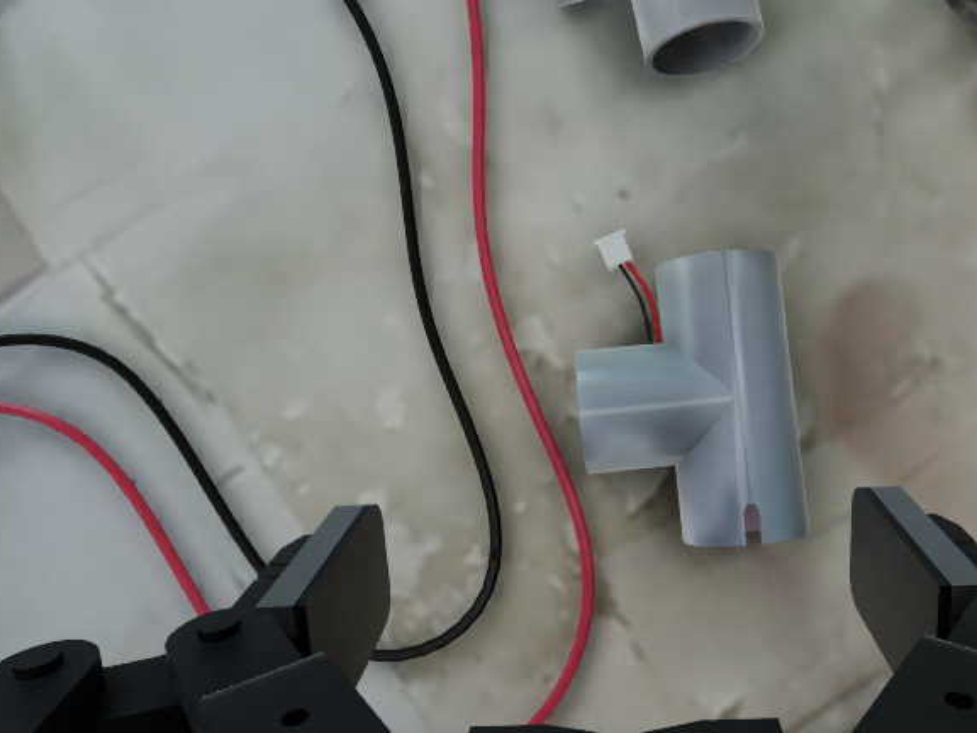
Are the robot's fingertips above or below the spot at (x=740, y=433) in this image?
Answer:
below
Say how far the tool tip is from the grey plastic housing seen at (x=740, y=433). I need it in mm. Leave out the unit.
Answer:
65
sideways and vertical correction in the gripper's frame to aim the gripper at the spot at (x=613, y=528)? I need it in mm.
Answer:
right: 1 / down: 36
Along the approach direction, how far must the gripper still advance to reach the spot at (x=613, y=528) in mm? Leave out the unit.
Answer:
82
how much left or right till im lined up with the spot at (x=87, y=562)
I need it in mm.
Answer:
left: 153
